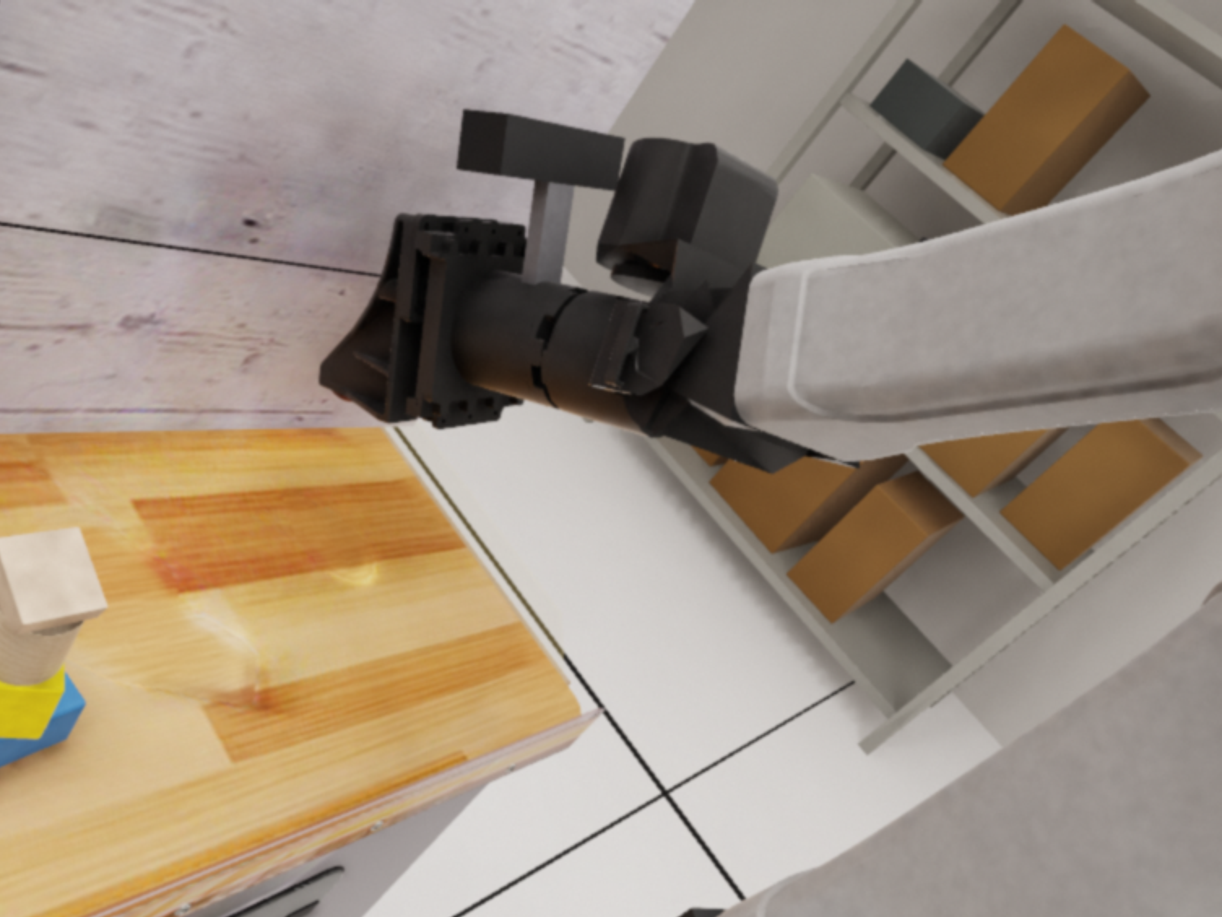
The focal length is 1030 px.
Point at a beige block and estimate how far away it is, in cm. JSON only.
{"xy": [59, 569], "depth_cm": 34.7}
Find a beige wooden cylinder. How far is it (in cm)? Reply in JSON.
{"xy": [47, 654], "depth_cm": 35.1}
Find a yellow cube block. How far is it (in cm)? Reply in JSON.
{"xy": [10, 717], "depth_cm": 36.6}
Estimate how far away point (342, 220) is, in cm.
53.3
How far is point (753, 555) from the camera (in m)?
2.334
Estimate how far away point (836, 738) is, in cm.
216.3
